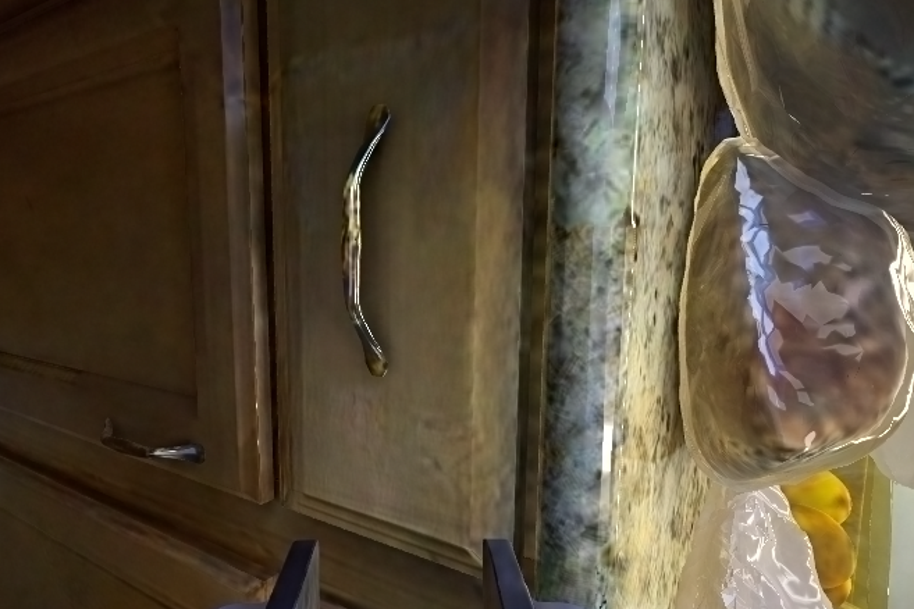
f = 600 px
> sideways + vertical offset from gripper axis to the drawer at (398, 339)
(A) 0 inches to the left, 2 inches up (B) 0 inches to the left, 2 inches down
A
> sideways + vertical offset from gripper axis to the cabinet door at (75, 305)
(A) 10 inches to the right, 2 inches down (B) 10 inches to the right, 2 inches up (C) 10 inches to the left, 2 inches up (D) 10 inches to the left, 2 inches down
C
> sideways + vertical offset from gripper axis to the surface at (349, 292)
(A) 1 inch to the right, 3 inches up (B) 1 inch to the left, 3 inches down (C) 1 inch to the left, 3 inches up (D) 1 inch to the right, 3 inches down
C
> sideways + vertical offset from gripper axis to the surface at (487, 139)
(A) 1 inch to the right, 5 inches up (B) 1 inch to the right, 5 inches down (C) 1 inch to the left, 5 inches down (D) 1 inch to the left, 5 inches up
A
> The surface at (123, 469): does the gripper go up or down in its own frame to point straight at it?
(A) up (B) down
B
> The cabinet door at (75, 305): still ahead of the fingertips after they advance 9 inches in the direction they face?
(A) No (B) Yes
B
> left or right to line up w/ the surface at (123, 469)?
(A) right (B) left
B
